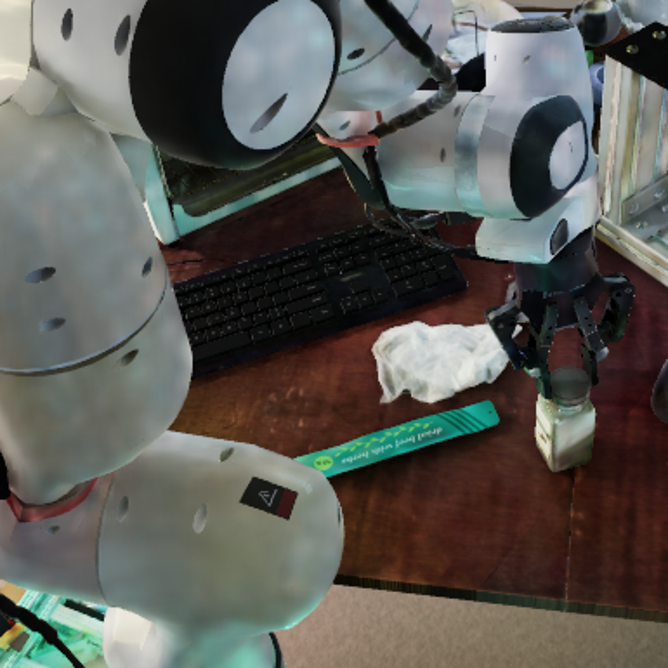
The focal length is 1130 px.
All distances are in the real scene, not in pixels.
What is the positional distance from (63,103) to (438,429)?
28.56 inches

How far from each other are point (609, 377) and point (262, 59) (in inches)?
32.53

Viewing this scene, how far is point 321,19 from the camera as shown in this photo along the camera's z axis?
0.483 metres

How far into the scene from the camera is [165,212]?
4.445ft

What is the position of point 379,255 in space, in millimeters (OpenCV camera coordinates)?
(54, -93, 1336)

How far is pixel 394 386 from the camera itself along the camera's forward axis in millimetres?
1223

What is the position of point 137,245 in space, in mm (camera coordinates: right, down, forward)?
(-93, -42, 543)

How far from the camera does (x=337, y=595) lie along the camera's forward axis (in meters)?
1.934

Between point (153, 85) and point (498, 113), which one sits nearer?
point (153, 85)

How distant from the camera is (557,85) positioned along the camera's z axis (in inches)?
33.52

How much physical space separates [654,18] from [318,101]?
130.8 centimetres

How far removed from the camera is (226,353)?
1271mm

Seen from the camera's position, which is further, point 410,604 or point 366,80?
point 410,604

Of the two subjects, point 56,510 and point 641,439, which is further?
point 641,439

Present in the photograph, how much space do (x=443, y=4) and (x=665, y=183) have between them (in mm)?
737

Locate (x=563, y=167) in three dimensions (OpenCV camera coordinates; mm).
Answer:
(171, -125, 833)

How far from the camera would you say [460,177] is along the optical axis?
2.720 feet

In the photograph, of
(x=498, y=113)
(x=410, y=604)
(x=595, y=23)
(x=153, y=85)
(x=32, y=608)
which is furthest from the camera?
(x=410, y=604)

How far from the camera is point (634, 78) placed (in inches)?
45.27

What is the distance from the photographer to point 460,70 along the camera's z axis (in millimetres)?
1542

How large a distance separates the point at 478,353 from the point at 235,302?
28.8 cm

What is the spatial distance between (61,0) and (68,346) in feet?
0.516

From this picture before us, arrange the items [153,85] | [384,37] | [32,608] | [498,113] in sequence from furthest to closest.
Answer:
[32,608] > [498,113] > [384,37] > [153,85]
